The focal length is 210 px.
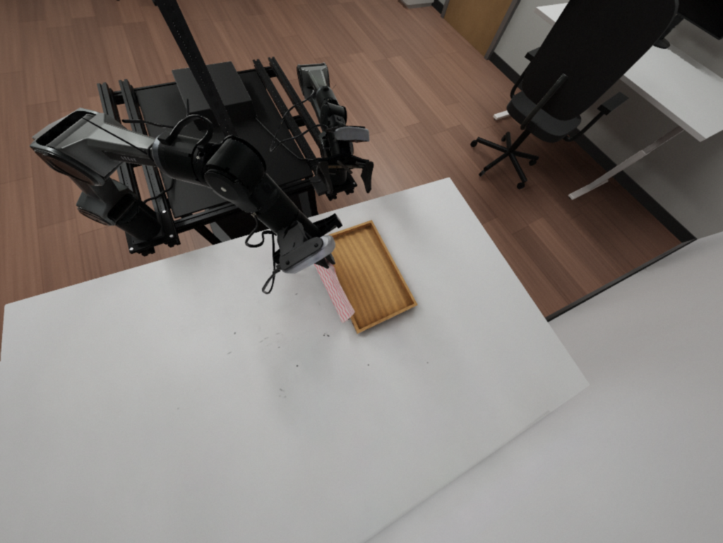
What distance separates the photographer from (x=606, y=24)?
105.3cm

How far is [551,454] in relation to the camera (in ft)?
1.556

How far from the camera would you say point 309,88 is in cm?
72.0

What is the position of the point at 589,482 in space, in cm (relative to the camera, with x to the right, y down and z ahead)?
(41.5, 38.3, 38.8)

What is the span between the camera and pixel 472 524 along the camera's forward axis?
0.405 metres

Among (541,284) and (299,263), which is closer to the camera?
(299,263)

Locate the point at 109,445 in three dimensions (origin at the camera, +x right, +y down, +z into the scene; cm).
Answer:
(-56.4, 38.7, 47.7)

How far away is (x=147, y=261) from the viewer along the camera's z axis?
1357mm

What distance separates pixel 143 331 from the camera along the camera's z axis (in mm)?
561

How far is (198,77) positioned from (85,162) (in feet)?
0.935

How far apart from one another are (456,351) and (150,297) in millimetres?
883

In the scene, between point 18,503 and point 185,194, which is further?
point 185,194

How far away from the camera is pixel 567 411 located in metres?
0.581

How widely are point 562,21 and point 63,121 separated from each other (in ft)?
6.811

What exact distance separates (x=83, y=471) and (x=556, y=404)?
116.6 cm

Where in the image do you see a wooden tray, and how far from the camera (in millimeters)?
(385, 250), 702 millimeters

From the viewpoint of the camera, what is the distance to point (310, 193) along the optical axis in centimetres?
104.9

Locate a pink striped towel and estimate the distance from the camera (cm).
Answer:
[330, 277], 57.5 cm

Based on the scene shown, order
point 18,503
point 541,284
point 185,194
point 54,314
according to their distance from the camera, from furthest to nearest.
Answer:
1. point 541,284
2. point 185,194
3. point 54,314
4. point 18,503
